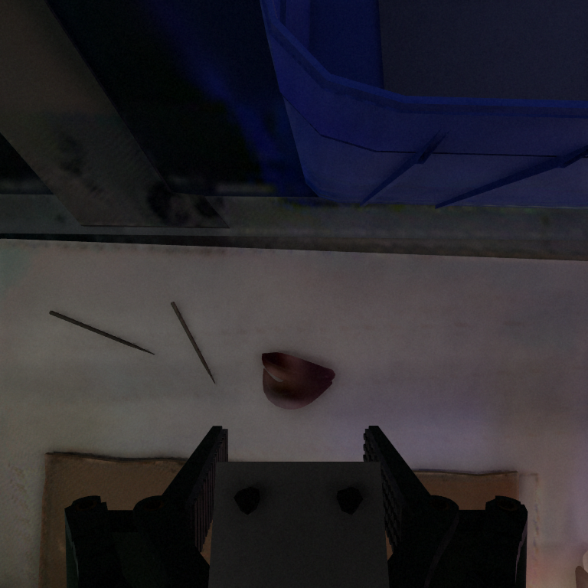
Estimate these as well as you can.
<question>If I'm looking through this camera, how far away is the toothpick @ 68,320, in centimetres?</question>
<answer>It's 27 cm away.</answer>
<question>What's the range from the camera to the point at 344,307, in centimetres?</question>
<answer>Its depth is about 28 cm.</answer>
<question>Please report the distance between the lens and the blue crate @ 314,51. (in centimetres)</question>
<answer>The camera is 28 cm from the blue crate @ 314,51.</answer>
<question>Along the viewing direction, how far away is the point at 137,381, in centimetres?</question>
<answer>Depth: 28 cm.</answer>
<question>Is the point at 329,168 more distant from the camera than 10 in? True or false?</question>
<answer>False.</answer>
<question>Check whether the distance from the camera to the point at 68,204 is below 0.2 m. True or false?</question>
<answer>False.</answer>
